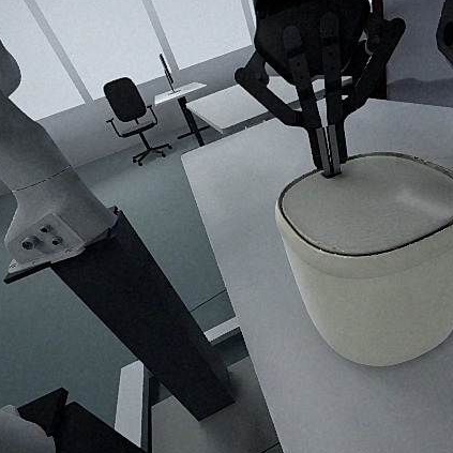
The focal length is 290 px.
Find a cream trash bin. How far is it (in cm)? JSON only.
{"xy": [396, 287], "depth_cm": 16.8}
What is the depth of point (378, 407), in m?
0.213
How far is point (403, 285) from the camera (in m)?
0.168
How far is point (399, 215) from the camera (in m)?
0.178
